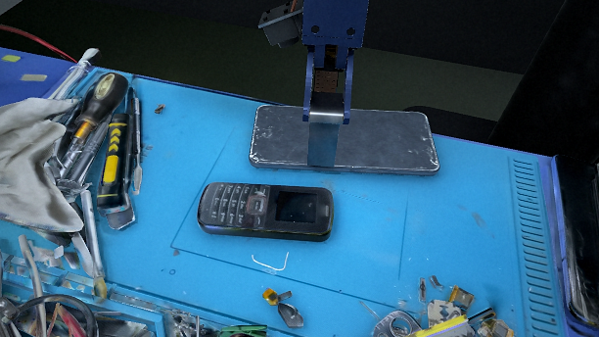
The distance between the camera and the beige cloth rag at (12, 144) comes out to 0.303 m.
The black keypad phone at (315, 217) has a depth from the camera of 0.295 m.
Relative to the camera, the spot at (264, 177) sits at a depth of 0.335 m.
